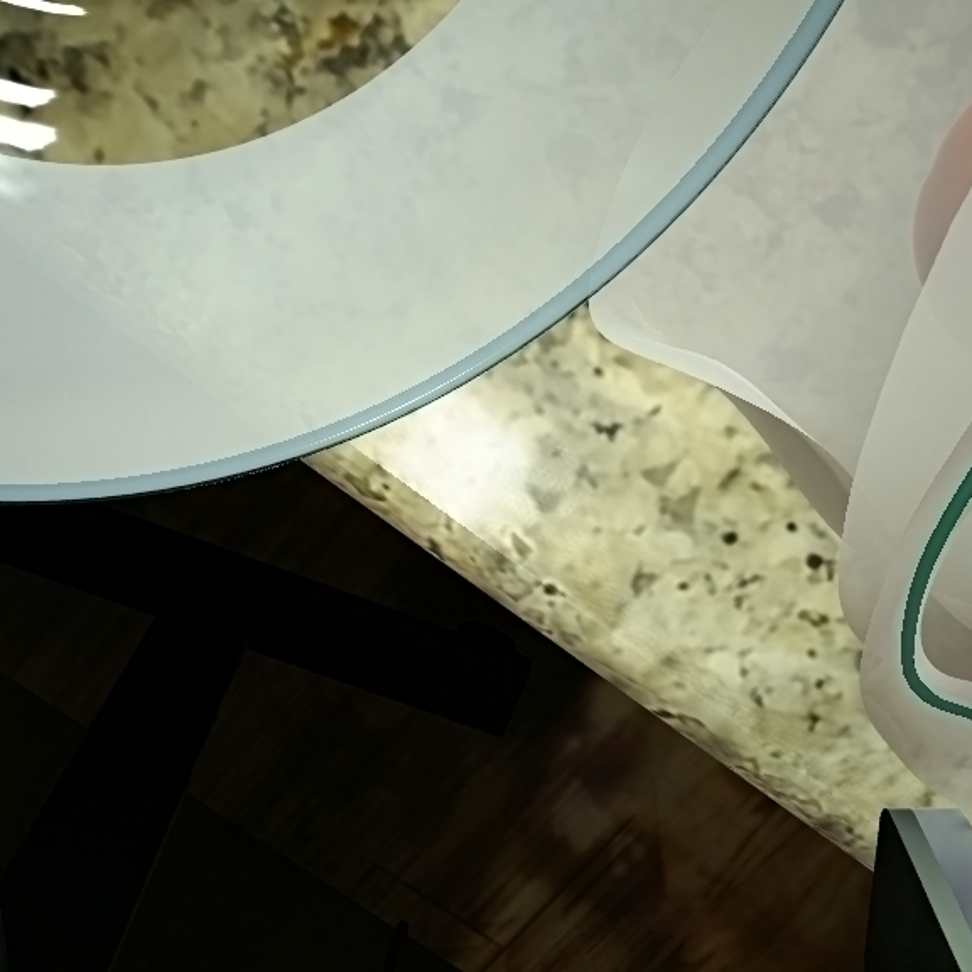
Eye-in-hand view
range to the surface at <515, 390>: 30.7 cm.
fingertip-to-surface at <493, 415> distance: 17.6 cm.
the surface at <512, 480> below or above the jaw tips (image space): Above.
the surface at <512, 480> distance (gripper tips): 17.8 cm.
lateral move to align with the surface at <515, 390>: Right 1.3 cm.
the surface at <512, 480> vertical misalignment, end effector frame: Down 2.8 cm.
